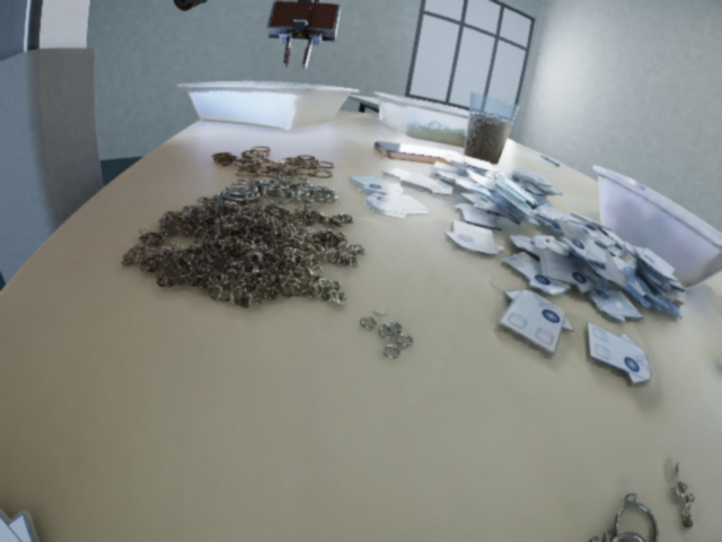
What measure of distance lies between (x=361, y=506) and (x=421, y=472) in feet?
0.07

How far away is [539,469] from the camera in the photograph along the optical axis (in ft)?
0.30

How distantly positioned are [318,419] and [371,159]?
37.5cm

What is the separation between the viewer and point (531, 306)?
172mm

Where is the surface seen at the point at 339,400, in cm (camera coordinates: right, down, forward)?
(-0.8, 4.6, 11.1)

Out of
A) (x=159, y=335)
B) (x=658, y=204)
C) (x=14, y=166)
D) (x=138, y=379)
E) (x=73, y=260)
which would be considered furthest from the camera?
(x=658, y=204)

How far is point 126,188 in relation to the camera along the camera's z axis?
250 millimetres

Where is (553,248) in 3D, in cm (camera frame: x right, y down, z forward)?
(15.6, -1.8, 23.5)

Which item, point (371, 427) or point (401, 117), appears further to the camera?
point (401, 117)

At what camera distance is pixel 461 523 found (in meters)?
0.07

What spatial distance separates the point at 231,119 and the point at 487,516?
2.220 feet

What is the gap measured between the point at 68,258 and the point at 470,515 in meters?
0.25

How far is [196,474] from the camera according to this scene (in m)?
0.08

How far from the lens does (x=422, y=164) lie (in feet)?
1.46

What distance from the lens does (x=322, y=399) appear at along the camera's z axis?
0.11m

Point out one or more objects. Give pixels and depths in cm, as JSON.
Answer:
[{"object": "flat white card", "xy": [442, 189], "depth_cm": 33.5}, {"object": "white bin", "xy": [210, 107], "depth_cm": 55.5}, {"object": "translucent cylinder container", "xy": [498, 121], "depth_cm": 50.9}]

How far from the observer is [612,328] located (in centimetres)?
17.0

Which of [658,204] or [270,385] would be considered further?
[658,204]
